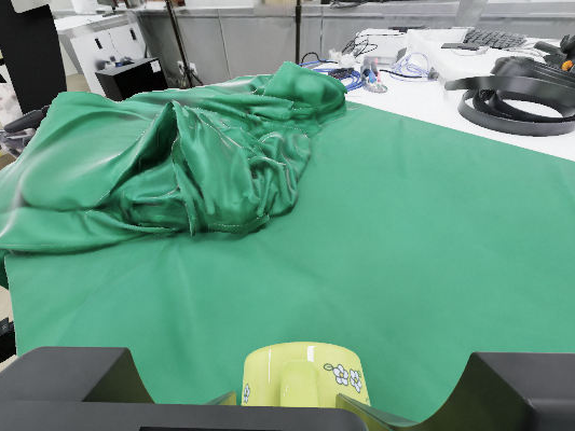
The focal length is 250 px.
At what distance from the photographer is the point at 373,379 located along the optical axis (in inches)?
8.60

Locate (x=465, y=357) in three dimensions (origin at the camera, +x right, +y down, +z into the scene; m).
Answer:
(0.148, 0.120, 0.230)

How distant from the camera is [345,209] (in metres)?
0.361

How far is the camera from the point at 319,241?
321 mm

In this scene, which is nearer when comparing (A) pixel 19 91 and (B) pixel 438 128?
(B) pixel 438 128

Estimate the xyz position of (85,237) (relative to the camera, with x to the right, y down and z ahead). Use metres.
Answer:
(-0.270, 0.029, 0.311)

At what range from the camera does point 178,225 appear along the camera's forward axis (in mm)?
329

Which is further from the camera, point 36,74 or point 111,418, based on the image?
point 36,74

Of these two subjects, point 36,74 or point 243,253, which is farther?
point 36,74

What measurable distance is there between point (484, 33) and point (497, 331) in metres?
1.119

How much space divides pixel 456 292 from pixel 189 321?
273mm

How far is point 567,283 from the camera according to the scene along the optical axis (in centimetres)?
27.6

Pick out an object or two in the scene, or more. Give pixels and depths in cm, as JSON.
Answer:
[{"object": "black coiled band", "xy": [517, 84], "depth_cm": 51.0}]

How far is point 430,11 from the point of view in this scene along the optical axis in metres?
1.267

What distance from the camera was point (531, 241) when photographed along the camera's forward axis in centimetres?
31.4

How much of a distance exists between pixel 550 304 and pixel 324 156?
326 mm

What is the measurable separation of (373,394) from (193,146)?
30.1 cm

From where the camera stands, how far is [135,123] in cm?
47.5
